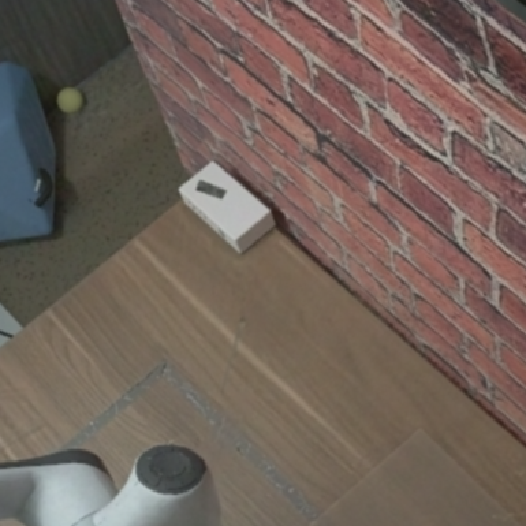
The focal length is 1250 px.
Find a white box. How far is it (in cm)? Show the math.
Pixel: (226, 211)
Endpoints: (209, 226), (245, 186)
Size in the image = sqrt((245 - 209)^2 + (226 - 186)^2) = 54 px
Actual size ≈ 8.2 cm
Depth = focal length * actual size / size in the image = 1250 * 8.2 / 54 = 189.8 cm
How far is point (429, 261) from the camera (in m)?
1.50
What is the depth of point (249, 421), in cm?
172.8
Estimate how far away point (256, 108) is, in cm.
164.1
